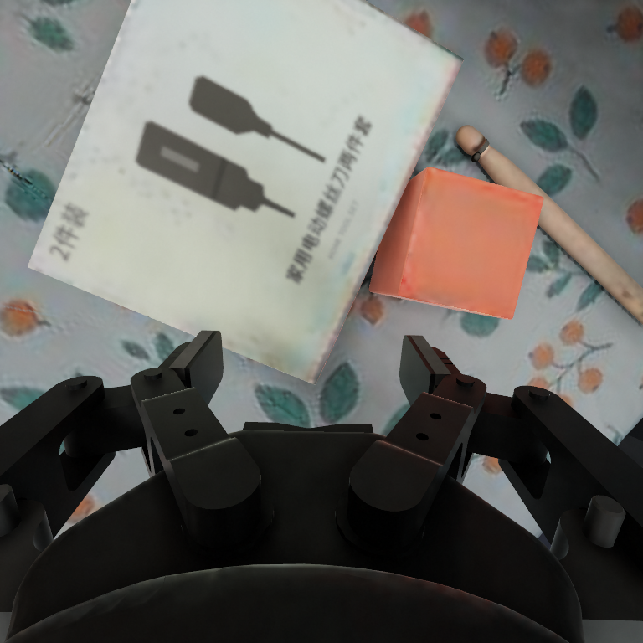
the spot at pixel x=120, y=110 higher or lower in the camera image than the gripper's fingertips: higher
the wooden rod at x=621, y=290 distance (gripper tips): 25.4 centimeters
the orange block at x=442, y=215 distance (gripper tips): 10.3 centimeters
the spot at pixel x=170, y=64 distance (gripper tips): 16.3 centimeters
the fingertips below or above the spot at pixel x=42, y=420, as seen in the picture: above
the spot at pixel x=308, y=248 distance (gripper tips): 7.3 centimeters
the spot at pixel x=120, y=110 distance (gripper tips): 15.8 centimeters
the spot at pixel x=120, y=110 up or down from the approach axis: up
